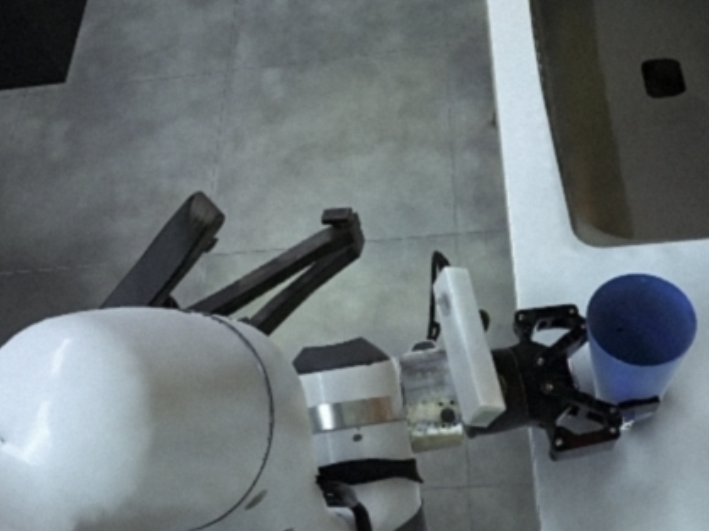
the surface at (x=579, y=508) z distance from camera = 0.79 m
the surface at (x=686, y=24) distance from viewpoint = 1.35 m
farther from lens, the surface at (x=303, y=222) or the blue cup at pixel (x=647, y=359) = The surface at (x=303, y=222)
